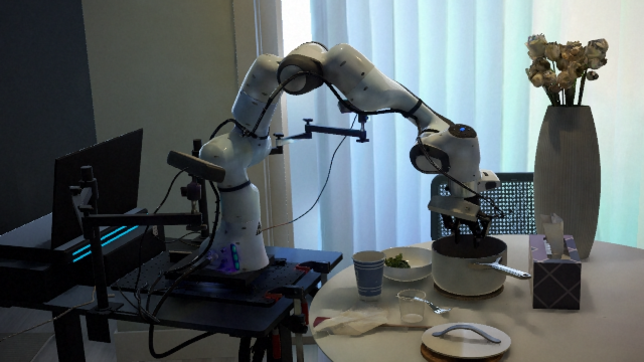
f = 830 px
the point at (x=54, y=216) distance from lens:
2.29 m
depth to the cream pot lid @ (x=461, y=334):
1.94 m
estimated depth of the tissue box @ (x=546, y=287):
2.07 m
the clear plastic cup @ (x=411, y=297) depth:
2.09 m
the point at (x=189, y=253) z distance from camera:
2.51 m
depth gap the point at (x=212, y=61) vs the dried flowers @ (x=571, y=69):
1.04 m
